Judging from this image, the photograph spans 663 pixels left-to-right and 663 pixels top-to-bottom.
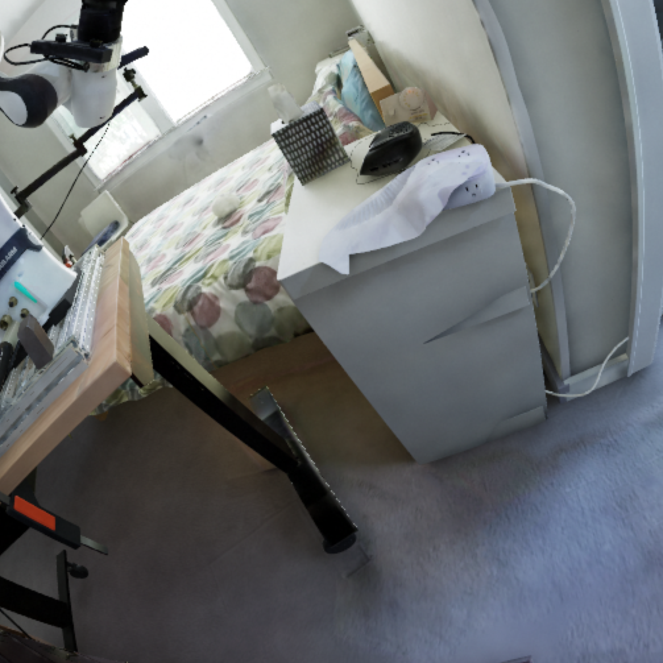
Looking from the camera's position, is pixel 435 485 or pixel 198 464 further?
pixel 198 464

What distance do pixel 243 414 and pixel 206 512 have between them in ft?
1.927

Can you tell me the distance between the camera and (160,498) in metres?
1.392

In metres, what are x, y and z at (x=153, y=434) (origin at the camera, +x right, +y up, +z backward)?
(-0.808, -0.470, -1.679)

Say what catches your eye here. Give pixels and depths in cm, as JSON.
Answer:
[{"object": "white wrinkled sheet", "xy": [376, 212], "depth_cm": 56.1}, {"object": "black electronic gadget", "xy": [388, 146], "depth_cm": 61.8}]

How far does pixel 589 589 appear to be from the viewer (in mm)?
598

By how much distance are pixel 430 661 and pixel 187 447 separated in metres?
1.177

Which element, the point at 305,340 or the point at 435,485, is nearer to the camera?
the point at 435,485

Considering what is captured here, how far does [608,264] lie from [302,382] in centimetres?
106.4

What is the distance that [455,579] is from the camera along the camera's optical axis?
0.769m

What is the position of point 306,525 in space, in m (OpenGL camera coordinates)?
(-0.076, -0.545, -1.051)

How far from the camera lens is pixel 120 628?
1.050 meters

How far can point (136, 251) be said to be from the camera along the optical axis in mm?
2118

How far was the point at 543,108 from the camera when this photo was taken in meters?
0.442

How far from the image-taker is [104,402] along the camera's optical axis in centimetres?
160.5

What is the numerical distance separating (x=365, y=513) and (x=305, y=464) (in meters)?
0.207

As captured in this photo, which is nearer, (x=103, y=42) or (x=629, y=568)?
(x=103, y=42)

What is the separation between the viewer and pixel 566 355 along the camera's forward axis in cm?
80.1
